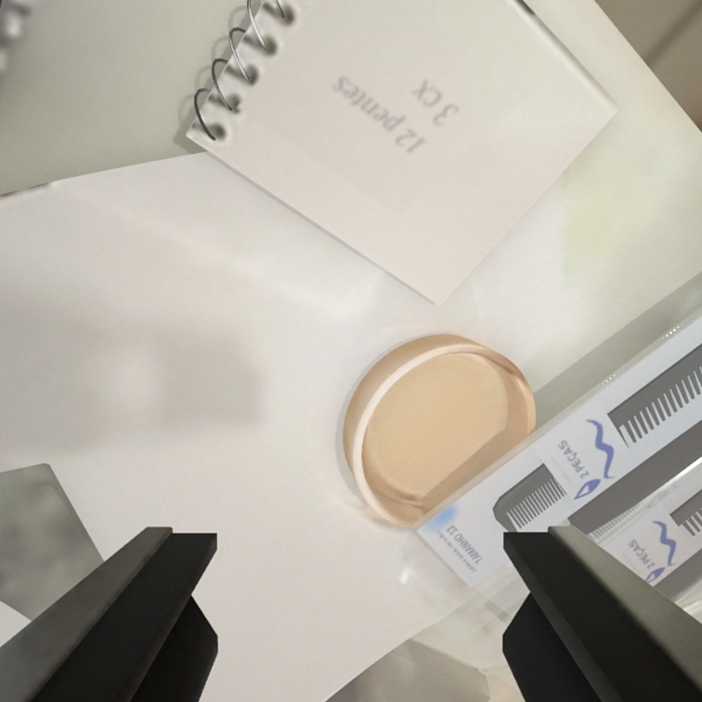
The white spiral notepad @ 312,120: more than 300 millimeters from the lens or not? no
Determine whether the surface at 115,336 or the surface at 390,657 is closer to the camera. Looks like the surface at 115,336.
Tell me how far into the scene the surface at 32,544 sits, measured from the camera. Estimated at 240 millimeters.
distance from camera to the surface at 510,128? I'd estimate 274 millimeters.
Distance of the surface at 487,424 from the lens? About 329 millimeters.
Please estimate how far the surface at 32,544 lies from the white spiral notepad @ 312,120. About 161 millimeters.
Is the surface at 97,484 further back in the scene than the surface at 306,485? no
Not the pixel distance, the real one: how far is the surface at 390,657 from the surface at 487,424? 123 millimeters or so.
